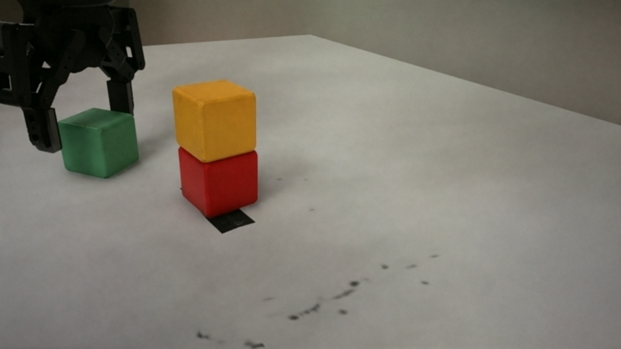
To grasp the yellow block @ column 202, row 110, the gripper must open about 65 mm.
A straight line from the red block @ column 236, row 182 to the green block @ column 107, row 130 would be 131 mm long.
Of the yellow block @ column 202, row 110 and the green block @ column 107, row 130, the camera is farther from the green block.
